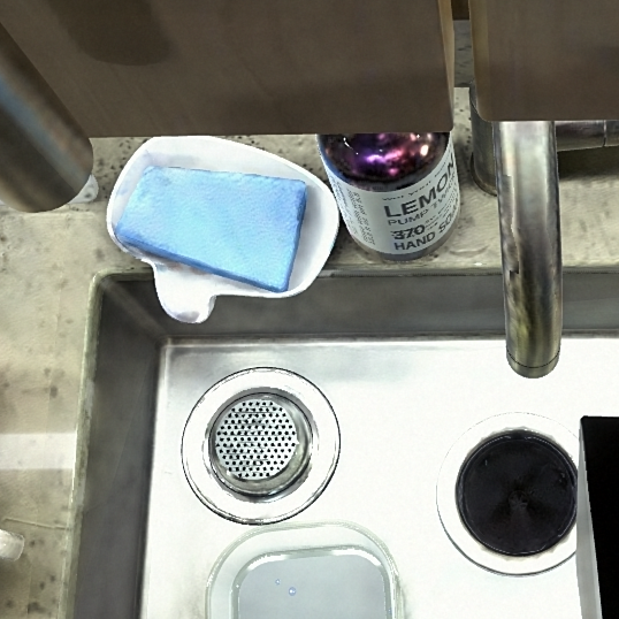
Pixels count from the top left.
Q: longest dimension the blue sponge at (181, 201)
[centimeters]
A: 10.7 cm
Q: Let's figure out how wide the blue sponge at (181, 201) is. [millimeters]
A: 63 mm
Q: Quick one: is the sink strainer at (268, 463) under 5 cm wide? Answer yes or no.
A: no
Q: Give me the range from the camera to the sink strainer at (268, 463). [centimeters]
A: 91.3 cm
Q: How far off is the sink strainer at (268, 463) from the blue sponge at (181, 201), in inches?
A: 8.5 in
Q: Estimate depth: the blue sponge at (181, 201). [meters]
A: 0.797 m
